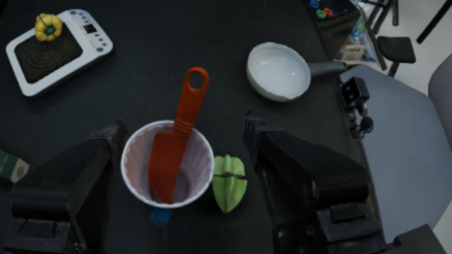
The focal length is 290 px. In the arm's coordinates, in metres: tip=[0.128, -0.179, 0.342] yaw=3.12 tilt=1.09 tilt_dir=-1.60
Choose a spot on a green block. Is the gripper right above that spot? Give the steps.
Green block: pixel (14, 166)
Where the gripper would land: (178, 205)
Error right in the image ≈ -0.237 m
Error up in the image ≈ 0.041 m
Image right, in the arm's axes = (cos(yaw), sin(yaw)) = (cos(3.12), sin(3.12)) = (-1.000, 0.022)
Image up, in the arm's axes = (-sin(yaw), cos(yaw)) = (-0.022, -1.000)
Move = error right · image right + error up · image up = -0.237 · (-1.000, 0.022) + 0.041 · (-0.022, -1.000) = (0.236, -0.046) m
New position = tip + move = (0.128, -0.179) + (0.236, -0.046) = (0.364, -0.225) m
Distance to move = √(0.236² + (-0.046)²) = 0.240 m
Lined up (within 0.02 m)? 0.240 ≥ 0.02, so no
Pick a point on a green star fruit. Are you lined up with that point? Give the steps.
Green star fruit: pixel (232, 186)
Where the gripper would land: (178, 205)
Error right in the image ≈ 0.069 m
Error up in the image ≈ 0.014 m
Image right, in the arm's axes = (cos(yaw), sin(yaw)) = (cos(3.12), sin(3.12)) = (-1.000, 0.022)
Image up, in the arm's axes = (-sin(yaw), cos(yaw)) = (-0.022, -1.000)
Move = error right · image right + error up · image up = 0.069 · (-1.000, 0.022) + 0.014 · (-0.022, -1.000) = (-0.069, -0.012) m
New position = tip + move = (0.128, -0.179) + (-0.069, -0.012) = (0.059, -0.191) m
Distance to move = √((-0.069)² + (-0.012)²) = 0.070 m
Lined up (within 0.02 m)? 0.070 ≥ 0.02, so no
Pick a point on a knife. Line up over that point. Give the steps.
Knife: pixel (159, 161)
Where the gripper would land: (178, 205)
Error right in the image ≈ -0.022 m
Error up in the image ≈ 0.046 m
Image right, in the arm's axes = (cos(yaw), sin(yaw)) = (cos(3.12), sin(3.12)) = (-1.000, 0.022)
Image up, in the arm's axes = (-sin(yaw), cos(yaw)) = (-0.022, -1.000)
Move = error right · image right + error up · image up = -0.022 · (-1.000, 0.022) + 0.046 · (-0.022, -1.000) = (0.021, -0.046) m
New position = tip + move = (0.128, -0.179) + (0.021, -0.046) = (0.149, -0.225) m
Distance to move = √(0.021² + (-0.046)²) = 0.051 m
Already lined up (within 0.02 m)? 0.051 ≥ 0.02, so no
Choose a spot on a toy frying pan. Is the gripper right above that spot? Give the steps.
Toy frying pan: pixel (271, 60)
Where the gripper would land: (178, 205)
Error right in the image ≈ 0.180 m
Error up in the image ≈ 0.251 m
Image right, in the arm's axes = (cos(yaw), sin(yaw)) = (cos(3.12), sin(3.12)) = (-1.000, 0.022)
Image up, in the arm's axes = (-sin(yaw), cos(yaw)) = (-0.022, -1.000)
Move = error right · image right + error up · image up = 0.180 · (-1.000, 0.022) + 0.251 · (-0.022, -1.000) = (-0.186, -0.247) m
New position = tip + move = (0.128, -0.179) + (-0.186, -0.247) = (-0.058, -0.426) m
Distance to move = √((-0.186)² + (-0.247)²) = 0.309 m
Lined up (within 0.02 m)? 0.309 ≥ 0.02, so no
